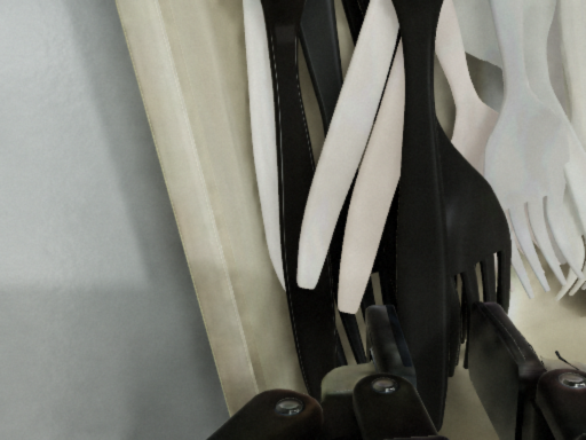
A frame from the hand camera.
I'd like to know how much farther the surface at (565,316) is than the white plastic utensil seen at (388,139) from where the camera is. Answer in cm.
Looks like 4.5 centimetres.
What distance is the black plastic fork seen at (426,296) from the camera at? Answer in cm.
Roughly 16.6 centimetres.
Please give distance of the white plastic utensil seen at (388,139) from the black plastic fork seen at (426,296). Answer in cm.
They're about 4.2 centimetres apart.
